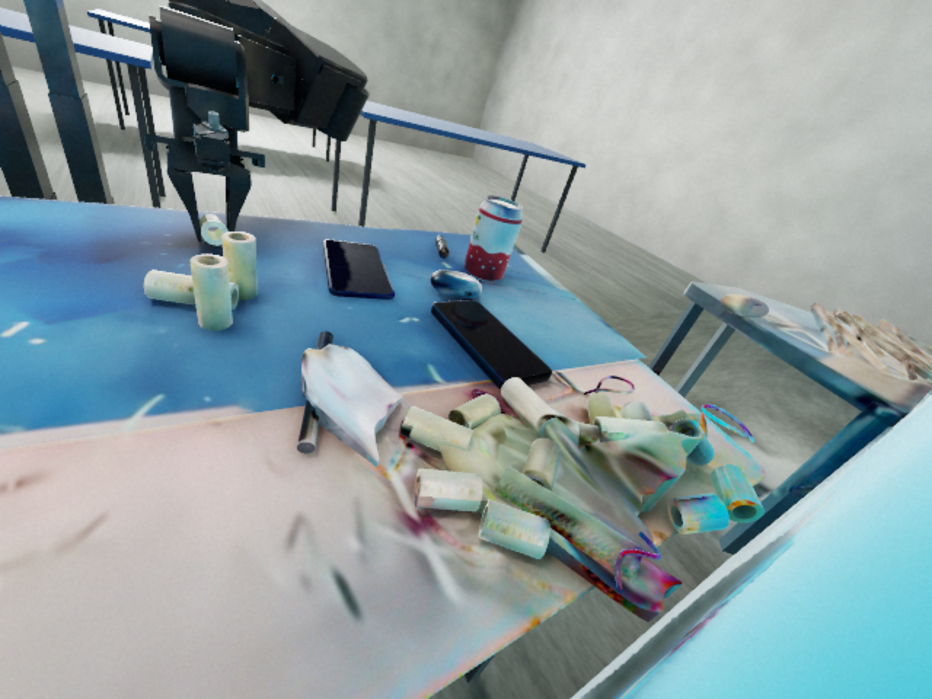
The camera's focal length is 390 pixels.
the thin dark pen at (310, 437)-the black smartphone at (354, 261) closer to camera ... The thin dark pen
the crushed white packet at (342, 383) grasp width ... 3.2 inches
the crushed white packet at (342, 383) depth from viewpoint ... 11.9 inches
